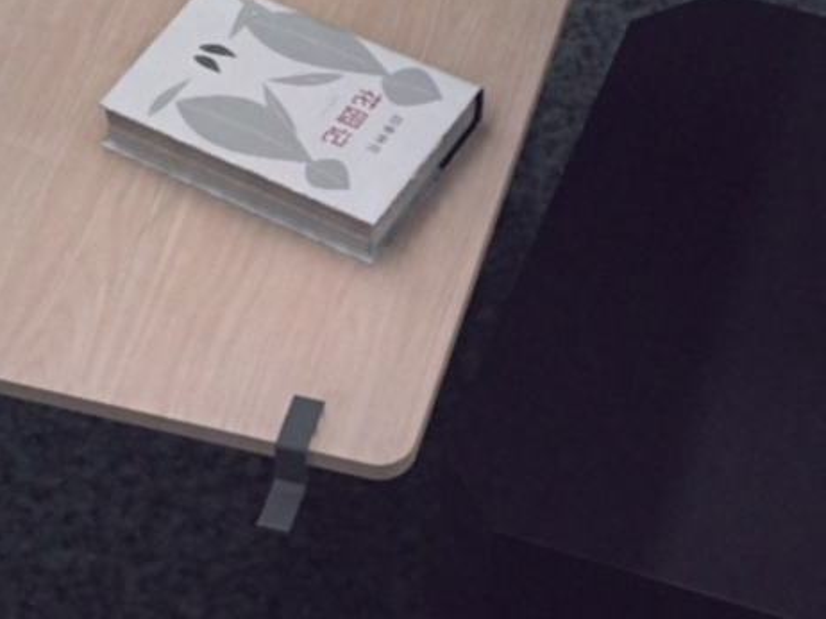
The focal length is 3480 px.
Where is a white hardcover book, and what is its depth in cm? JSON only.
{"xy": [279, 92], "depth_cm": 232.9}
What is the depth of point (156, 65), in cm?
234.7
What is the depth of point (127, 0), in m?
2.44
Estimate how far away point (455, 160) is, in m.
2.34
